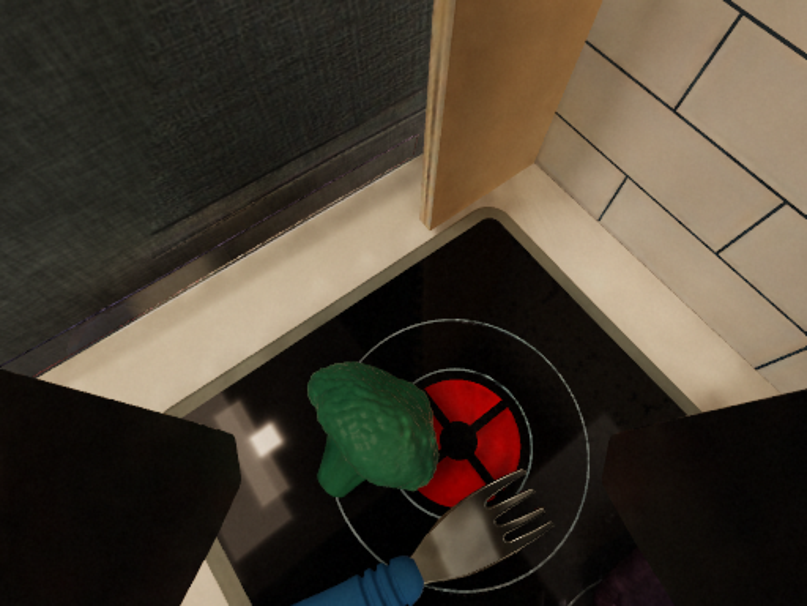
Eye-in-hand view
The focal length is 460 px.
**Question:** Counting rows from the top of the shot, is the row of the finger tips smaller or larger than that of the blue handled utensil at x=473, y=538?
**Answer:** smaller

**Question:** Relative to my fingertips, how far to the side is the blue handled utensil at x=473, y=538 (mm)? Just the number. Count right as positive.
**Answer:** 23

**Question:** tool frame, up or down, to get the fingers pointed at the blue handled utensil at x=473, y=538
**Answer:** down

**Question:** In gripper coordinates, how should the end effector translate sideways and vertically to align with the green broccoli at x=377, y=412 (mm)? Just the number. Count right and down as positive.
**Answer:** (-12, 27)

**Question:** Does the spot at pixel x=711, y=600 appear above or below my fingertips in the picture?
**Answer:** below

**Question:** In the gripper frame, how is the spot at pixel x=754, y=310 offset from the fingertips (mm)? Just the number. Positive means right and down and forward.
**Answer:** (143, 11, 106)

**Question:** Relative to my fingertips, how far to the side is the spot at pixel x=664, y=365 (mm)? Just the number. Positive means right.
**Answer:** 115

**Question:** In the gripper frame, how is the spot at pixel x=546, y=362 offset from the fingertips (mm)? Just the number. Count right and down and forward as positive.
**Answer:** (60, 37, 109)

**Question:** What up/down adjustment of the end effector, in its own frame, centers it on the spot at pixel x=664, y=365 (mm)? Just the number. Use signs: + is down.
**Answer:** 40

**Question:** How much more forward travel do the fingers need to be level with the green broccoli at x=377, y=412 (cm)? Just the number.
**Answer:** 5.5

